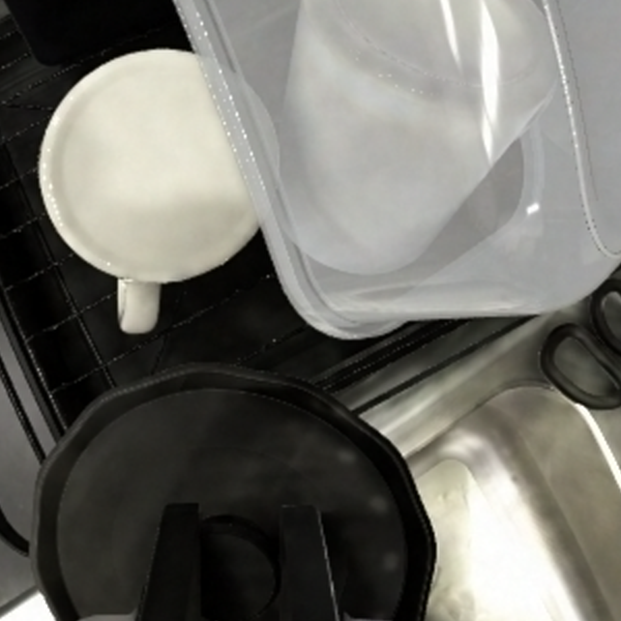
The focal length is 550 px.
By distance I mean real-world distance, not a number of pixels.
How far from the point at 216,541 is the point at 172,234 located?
10.3 cm

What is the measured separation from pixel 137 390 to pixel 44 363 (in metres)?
0.150

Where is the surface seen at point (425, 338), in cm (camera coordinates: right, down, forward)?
(4.3, 1.0, 20.7)

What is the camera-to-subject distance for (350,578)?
105mm

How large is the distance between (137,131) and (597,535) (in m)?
0.375

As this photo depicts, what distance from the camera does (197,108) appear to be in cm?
15.9

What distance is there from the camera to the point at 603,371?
305 mm

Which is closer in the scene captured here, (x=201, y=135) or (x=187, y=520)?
(x=187, y=520)

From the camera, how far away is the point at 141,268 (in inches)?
6.48

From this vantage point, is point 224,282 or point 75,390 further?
point 224,282

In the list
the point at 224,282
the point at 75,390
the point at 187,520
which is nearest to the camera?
the point at 187,520

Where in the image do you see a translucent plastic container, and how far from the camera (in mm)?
[458,69], 112 mm

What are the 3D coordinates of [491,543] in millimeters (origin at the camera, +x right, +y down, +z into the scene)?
(147, 176, 392)

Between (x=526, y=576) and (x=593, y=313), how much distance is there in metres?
0.224

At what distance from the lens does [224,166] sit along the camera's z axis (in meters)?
0.167

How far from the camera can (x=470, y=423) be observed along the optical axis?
1.320 ft

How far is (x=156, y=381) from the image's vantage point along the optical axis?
105 mm

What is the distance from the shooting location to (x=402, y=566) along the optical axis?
105mm
